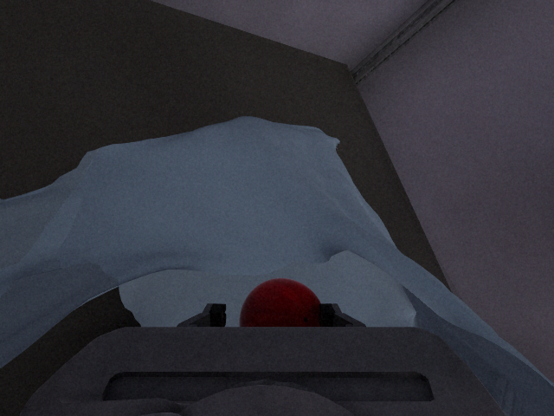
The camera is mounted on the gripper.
Between point (133, 398) and point (115, 334), the one that lies farther from the camera is point (115, 334).
Between point (186, 123) and point (313, 22), the one that lies farther from the camera is point (313, 22).
Between point (283, 113) and point (56, 328), the one that lies farther from the camera is point (283, 113).
